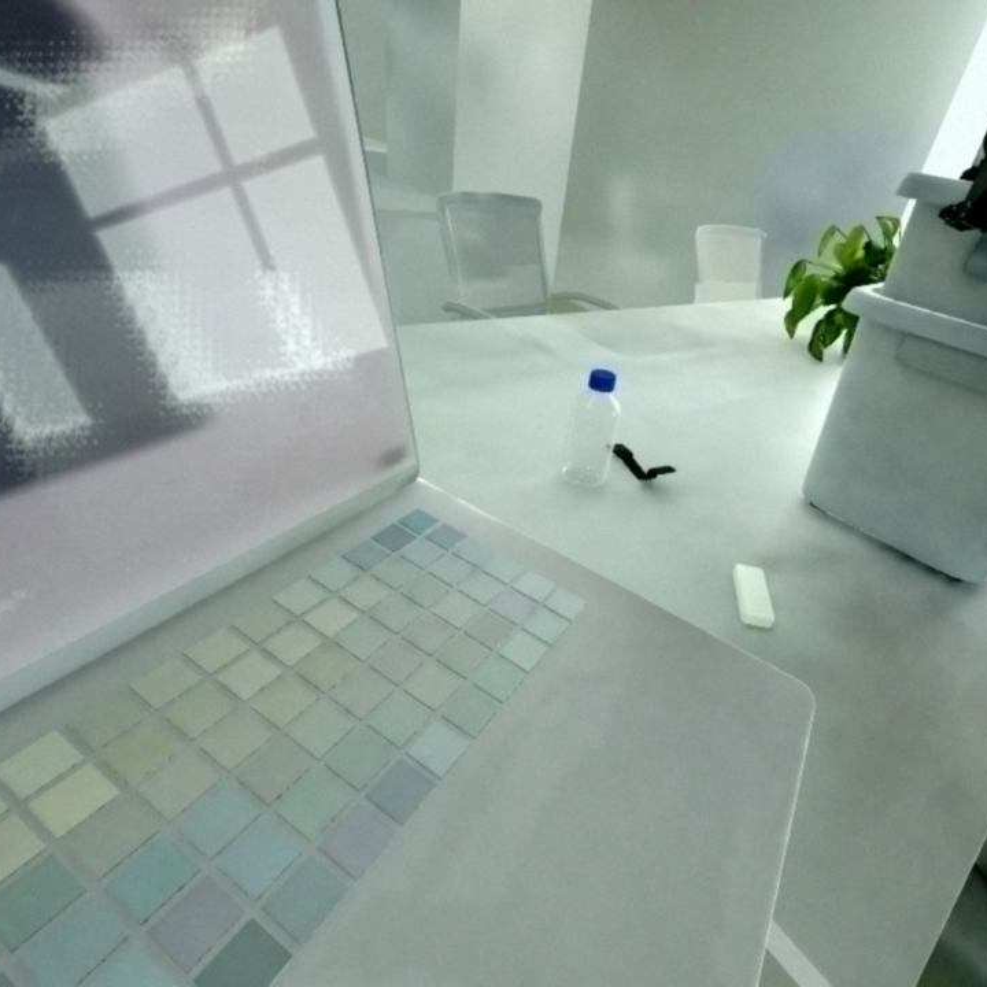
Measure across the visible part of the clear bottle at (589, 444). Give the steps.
Physical size ≈ 11.9 cm
Edges: (582, 486), (599, 392)
Apparent size = √((599 - 582)² + (486 - 392)²) = 96 px
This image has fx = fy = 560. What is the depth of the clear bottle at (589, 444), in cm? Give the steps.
Depth = focal length × physical size / apparent size = 560 × 11.9 / 96 = 69.4 cm
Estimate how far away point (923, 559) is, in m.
0.666
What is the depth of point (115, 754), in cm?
17.3
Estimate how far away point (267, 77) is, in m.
0.209
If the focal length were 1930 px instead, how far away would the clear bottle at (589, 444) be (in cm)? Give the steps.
Depth = focal length × physical size / apparent size = 1930 × 11.9 / 96 = 239.2 cm
